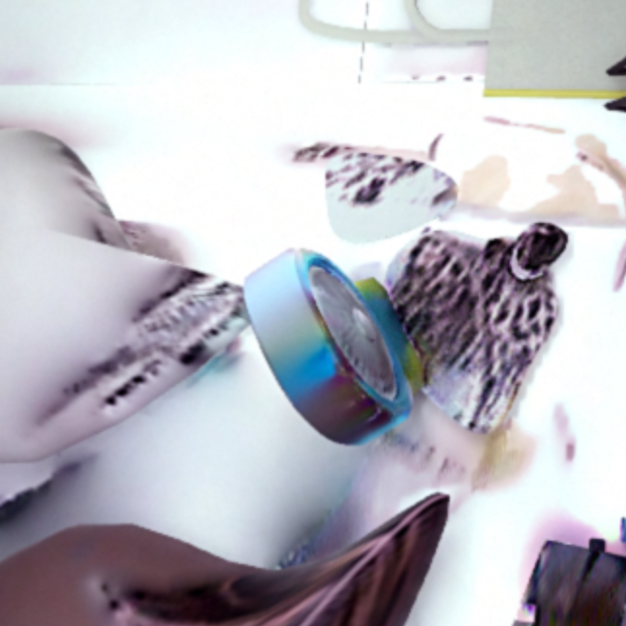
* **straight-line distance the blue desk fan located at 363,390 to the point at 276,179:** 0.45 metres
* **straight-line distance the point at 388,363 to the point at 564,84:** 0.48 metres
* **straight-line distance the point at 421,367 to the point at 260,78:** 0.53 metres
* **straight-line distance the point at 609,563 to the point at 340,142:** 0.70 metres
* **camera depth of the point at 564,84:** 1.38 metres
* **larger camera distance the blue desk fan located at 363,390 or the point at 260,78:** The point at 260,78
